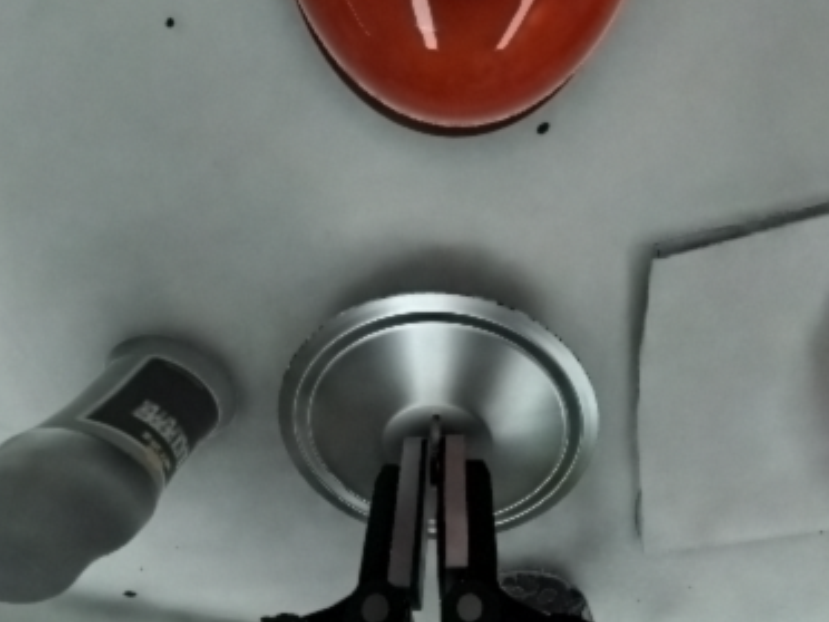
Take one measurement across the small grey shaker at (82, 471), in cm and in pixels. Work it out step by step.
Real span ≈ 3.6 cm
Edges: (37, 426), (141, 530)
Apparent span = √((141 − 37)² + (530 − 426)²) = 147 px
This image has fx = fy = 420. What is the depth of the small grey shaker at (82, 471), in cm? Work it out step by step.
Distance from the camera = focal length × real span / apparent span = 420 × 3.6 / 147 = 10.3 cm
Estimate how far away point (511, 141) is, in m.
0.111
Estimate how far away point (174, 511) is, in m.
0.188
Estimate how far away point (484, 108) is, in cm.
8.1
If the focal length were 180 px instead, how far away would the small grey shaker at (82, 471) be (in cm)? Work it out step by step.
Distance from the camera = focal length × real span / apparent span = 180 × 3.6 / 147 = 4.4 cm
